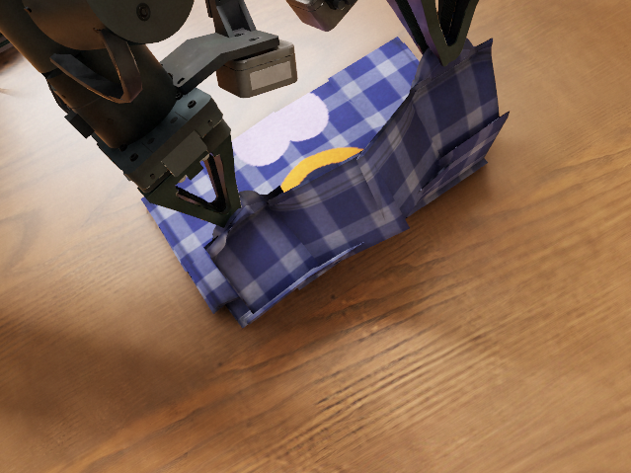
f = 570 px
Is the surface at 400,405 located more distant from the camera compared to the surface at 473,8? Reply YES or NO.
Answer:
YES.
Looking at this photo, is the surface at 98,32 or the surface at 299,279 farther from where the picture was taken? Answer in a sentence.
Answer:
The surface at 299,279 is farther.
If I drew a straight line from the surface at 98,32 to the surface at 208,452, how long would it be, in centimeters? Tell me briefly.
Answer:
Roughly 35.7 cm.
So how far away from us is the surface at 527,183 in this picture, in centimeters? Tell me briefly.
Answer:
Looks like 54.5 cm.
Say the depth of the surface at 304,401. In centimeters, please. Answer in a sentence.
Answer:
The depth is 48.3 cm.
